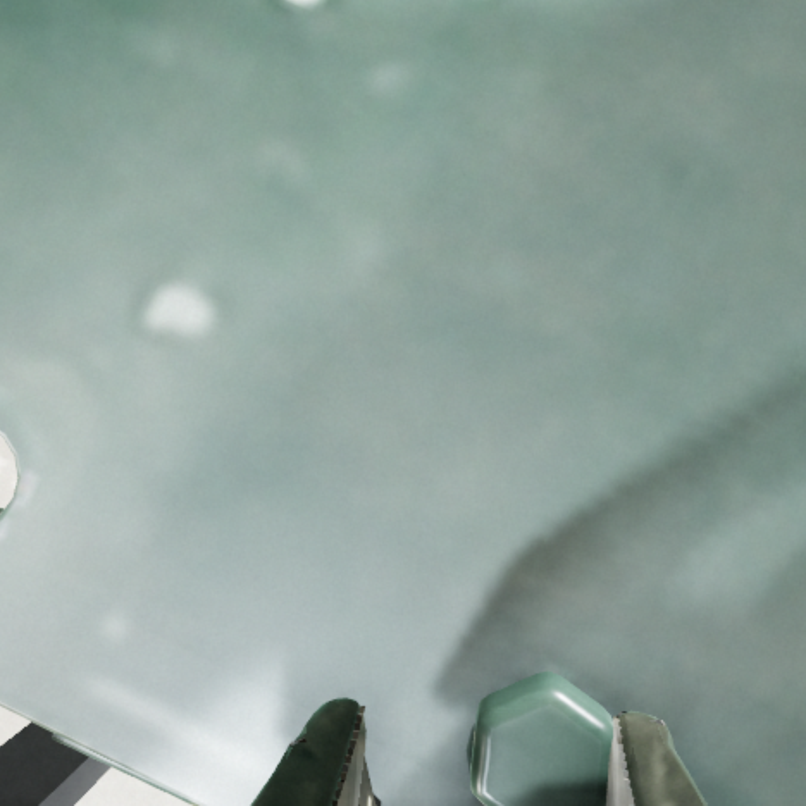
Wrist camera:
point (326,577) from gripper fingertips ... 27 mm.
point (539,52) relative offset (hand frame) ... Right by 4 mm / up by 63 mm / forward by 47 mm.
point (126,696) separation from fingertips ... 44 mm.
